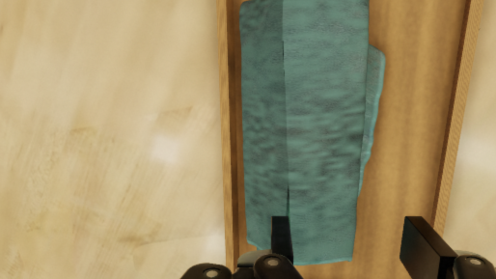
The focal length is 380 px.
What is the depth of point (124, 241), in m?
0.42
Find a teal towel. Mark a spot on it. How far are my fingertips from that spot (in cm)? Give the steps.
Where the fingertips would meet: at (342, 235), depth ≈ 16.9 cm
Teal towel: at (299, 47), depth ≈ 24.9 cm
Forward = object depth − fingertip depth = 24.9 − 16.9 = 8.0 cm
Right of the fingertips ≈ -1.5 cm
Down from the fingertips ≈ -11.2 cm
Straight-line distance = √(forward² + right² + down²) = √(8.0² + (-1.5)² + (-11.2)²) = 13.8 cm
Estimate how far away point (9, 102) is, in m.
0.40
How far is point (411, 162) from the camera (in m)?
0.31
